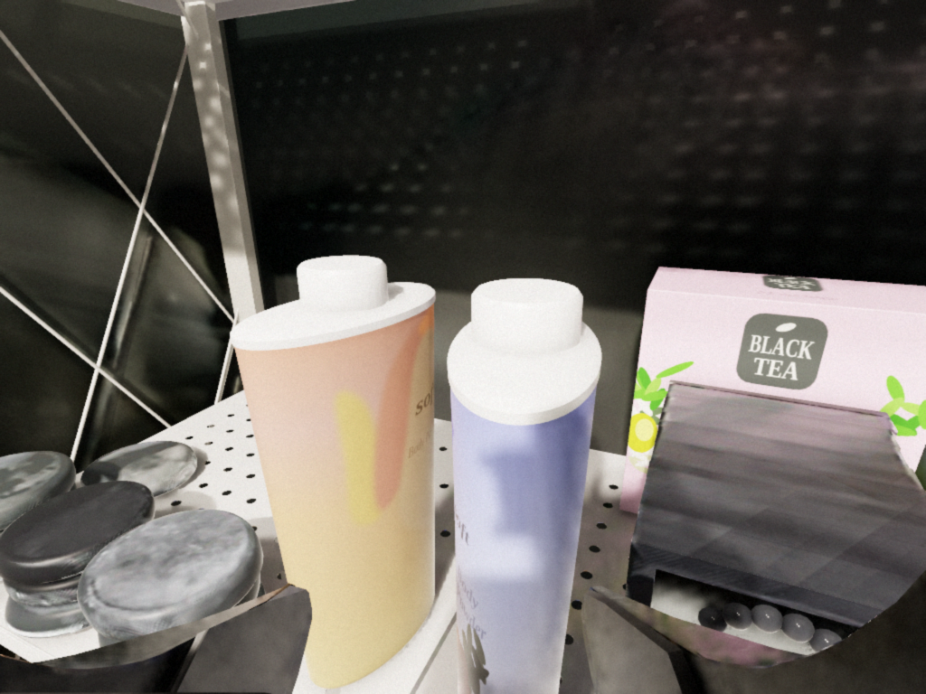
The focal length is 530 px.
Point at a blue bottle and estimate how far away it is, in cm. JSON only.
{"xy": [538, 389], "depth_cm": 14.8}
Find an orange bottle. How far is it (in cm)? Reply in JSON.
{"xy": [332, 367], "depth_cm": 20.9}
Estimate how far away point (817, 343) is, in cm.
30.3
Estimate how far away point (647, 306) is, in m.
0.337
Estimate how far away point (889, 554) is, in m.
0.197
